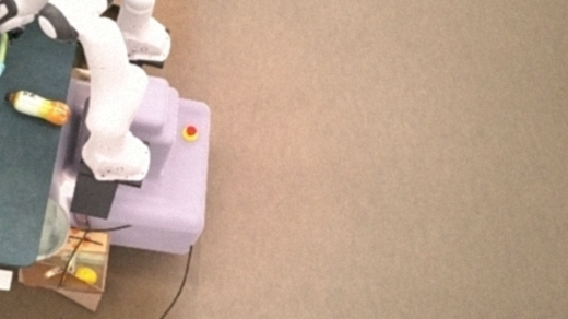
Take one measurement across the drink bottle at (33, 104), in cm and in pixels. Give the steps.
Physical size ≈ 19.9 cm
Opposite edges: (10, 97), (67, 116)
Size in the image = √((67 − 10)² + (116 − 97)²) = 60 px
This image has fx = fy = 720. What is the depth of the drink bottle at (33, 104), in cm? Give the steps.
Distance = focal length × physical size ÷ size in the image = 720 × 19.9 ÷ 60 = 238.8 cm
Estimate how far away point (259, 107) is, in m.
3.54
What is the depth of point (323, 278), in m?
3.17
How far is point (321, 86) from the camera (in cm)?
369.5
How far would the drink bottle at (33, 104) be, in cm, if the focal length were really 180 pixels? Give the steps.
Distance = focal length × physical size ÷ size in the image = 180 × 19.9 ÷ 60 = 59.7 cm
